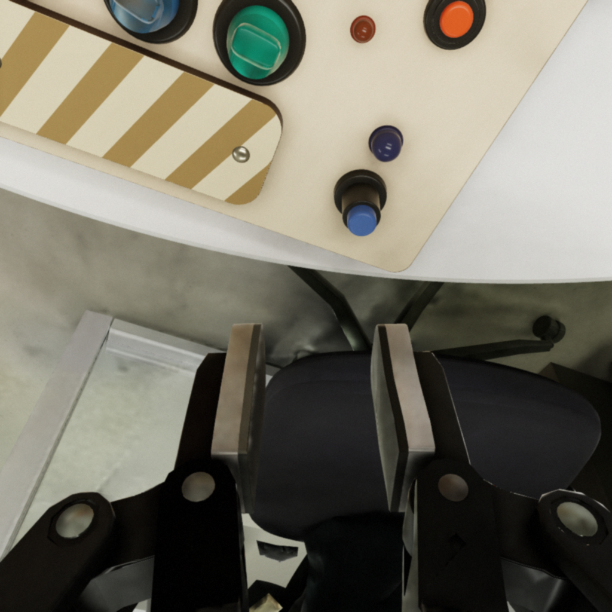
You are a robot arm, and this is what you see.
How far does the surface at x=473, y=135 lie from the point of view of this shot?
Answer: around 14.5 cm
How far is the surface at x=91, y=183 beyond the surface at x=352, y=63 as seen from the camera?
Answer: around 5.9 cm
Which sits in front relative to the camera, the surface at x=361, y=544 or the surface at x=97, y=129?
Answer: the surface at x=97, y=129
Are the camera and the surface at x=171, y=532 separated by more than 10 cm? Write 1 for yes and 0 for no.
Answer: 0
